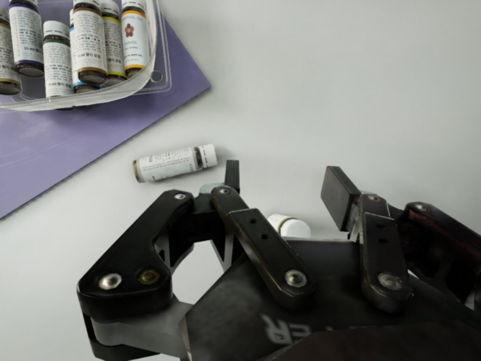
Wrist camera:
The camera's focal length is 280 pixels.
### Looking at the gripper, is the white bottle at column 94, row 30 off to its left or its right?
Left

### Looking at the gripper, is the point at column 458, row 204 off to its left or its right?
Right

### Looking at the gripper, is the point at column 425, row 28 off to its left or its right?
Right

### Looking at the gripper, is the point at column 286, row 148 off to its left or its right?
Right

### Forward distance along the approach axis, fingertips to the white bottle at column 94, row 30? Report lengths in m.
0.122 m

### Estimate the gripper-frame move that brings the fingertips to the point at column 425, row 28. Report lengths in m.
0.199 m right; 0.086 m up; 0.221 m forward

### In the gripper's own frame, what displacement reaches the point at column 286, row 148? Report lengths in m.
0.027 m right; 0.031 m down; 0.131 m forward

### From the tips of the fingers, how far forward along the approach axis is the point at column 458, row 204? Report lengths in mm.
118 mm

